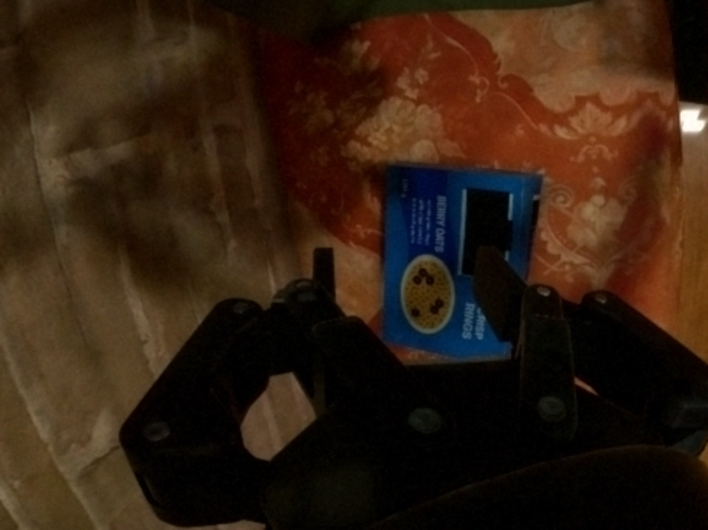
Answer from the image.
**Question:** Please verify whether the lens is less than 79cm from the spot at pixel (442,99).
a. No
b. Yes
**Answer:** b.

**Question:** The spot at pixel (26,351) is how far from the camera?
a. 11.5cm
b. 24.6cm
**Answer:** b.

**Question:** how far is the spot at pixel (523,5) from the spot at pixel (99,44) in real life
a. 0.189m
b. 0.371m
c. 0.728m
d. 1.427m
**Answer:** b.

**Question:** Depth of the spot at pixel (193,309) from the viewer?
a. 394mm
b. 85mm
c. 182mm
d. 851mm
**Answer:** a.

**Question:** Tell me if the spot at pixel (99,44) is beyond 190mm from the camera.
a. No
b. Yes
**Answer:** b.

